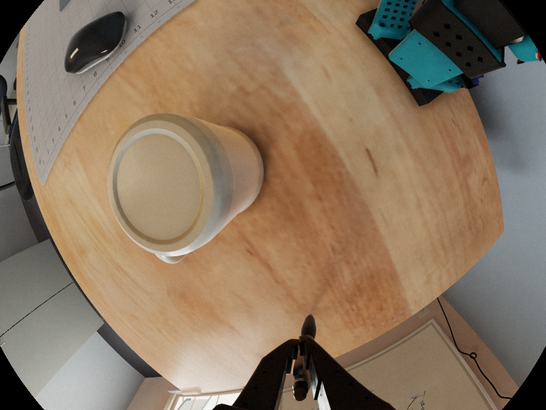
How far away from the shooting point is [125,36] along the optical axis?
5.76 inches

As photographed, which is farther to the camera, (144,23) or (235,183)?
(144,23)

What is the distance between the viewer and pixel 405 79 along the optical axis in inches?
5.58

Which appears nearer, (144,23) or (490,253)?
(144,23)

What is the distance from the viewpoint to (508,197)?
20.4cm

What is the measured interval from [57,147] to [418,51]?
41.1cm

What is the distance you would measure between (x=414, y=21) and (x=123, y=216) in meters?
0.183

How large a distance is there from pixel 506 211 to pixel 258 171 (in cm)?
44.9

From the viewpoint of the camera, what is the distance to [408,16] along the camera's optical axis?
0.352 ft

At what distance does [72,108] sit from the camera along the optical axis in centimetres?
16.8

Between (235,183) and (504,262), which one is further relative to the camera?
(504,262)

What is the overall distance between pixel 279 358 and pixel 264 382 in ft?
0.057

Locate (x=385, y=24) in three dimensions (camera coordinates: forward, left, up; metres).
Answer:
(0.115, -0.095, 0.152)

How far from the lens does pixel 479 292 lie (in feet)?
1.307

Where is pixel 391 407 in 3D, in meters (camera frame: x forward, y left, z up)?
(0.039, -0.040, -0.068)

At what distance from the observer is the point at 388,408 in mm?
39

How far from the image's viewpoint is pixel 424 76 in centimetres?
10.2
